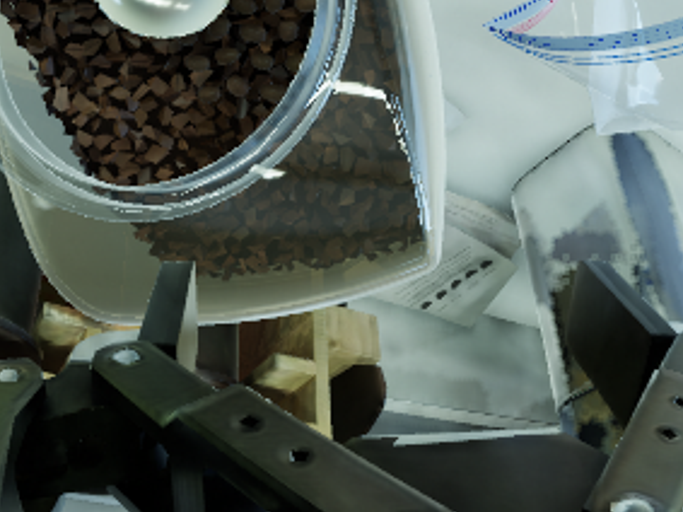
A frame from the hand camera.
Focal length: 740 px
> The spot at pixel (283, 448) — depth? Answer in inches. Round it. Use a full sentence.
Along the camera's viewing axis, the spot at pixel (283, 448) is 3 inches out.
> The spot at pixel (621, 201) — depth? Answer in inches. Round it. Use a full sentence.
Along the camera's viewing axis, the spot at pixel (621, 201) is 17 inches out.
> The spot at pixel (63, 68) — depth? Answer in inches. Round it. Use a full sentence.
Along the camera's viewing axis, the spot at pixel (63, 68) is 11 inches out.
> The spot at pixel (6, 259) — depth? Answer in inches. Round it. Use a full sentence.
Along the camera's viewing axis, the spot at pixel (6, 259) is 13 inches out.
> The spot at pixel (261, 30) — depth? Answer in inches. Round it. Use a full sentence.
Along the camera's viewing axis, the spot at pixel (261, 30) is 10 inches out.
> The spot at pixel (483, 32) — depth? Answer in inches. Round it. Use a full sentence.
Along the camera's viewing axis, the spot at pixel (483, 32) is 16 inches out.
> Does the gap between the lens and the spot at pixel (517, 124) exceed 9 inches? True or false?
True
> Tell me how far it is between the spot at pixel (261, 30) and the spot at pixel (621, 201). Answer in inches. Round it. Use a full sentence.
A string stretched from the spot at pixel (261, 30) to the spot at pixel (621, 201) would measure 11 inches.
